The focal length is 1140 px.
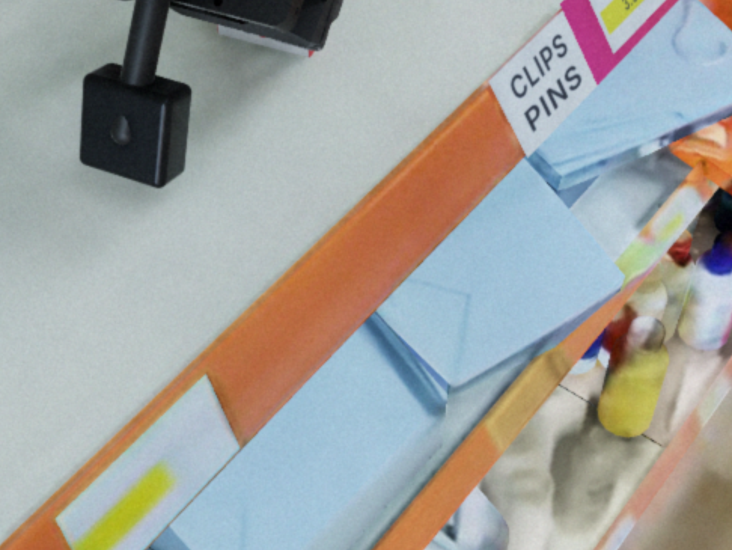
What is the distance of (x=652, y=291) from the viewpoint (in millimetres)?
1439

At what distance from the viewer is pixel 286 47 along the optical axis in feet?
1.875

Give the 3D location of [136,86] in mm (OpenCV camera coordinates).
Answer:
(-93, -76, 453)

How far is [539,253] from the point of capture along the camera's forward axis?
904 mm

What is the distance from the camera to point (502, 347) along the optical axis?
846mm

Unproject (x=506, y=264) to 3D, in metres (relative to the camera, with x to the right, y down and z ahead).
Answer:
(0.108, -0.009, 0.896)

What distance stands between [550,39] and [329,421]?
1.084 feet

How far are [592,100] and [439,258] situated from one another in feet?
0.743

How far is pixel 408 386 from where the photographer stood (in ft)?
2.667

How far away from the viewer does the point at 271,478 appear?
763mm

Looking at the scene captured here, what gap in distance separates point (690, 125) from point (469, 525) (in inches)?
21.68

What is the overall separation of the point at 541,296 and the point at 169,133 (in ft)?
1.572

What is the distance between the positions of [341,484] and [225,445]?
326 millimetres

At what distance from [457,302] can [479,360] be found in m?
0.056

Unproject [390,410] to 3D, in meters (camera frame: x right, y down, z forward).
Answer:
(0.017, 0.094, 0.800)

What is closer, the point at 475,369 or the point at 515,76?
the point at 515,76

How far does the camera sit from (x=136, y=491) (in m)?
0.422

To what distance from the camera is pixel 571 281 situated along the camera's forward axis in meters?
0.890

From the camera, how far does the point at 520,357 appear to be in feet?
2.798
